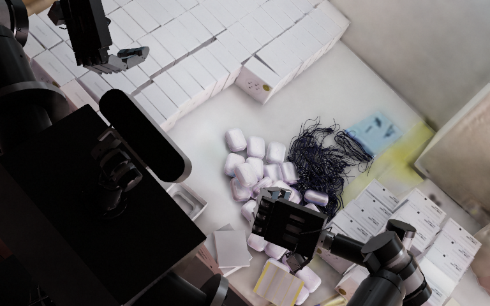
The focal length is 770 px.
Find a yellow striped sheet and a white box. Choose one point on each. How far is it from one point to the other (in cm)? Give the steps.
Yellow striped sheet: pixel (265, 281), depth ≈ 185.1 cm
White box: pixel (366, 220), depth ≈ 194.0 cm
Gap in the image plane ≈ 29.3 cm
Depth gap = 194.0 − 185.1 = 8.9 cm
Total distance = √(gap in the image plane² + depth gap²) = √(29.3² + 8.9²) = 30.6 cm
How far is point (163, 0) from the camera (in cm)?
207.6
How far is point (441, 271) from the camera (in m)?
1.831
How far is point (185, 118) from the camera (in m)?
2.027
